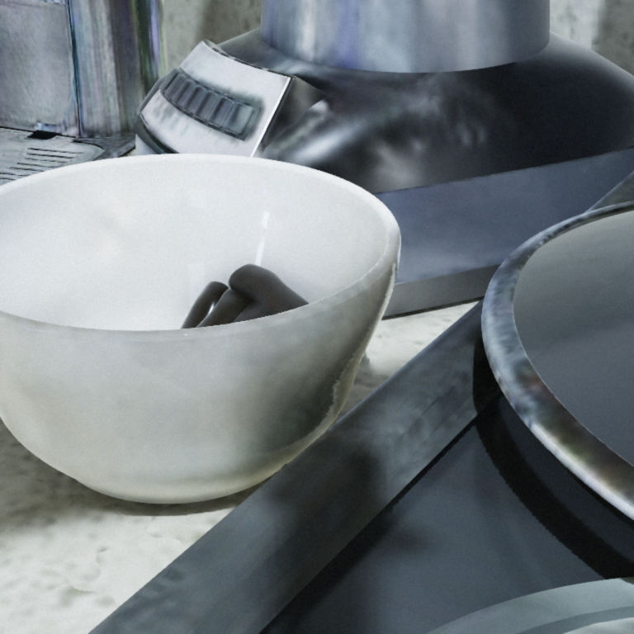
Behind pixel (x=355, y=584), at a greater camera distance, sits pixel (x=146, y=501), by 11 centimetres.
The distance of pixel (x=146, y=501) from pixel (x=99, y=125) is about 33 centimetres.
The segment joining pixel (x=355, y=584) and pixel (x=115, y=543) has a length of 12 centimetres.
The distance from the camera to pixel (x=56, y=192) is 47 centimetres.
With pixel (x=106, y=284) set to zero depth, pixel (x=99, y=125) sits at 21 centimetres.
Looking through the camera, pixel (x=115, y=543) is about 40 centimetres away.
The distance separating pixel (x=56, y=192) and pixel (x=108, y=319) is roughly 5 centimetres.
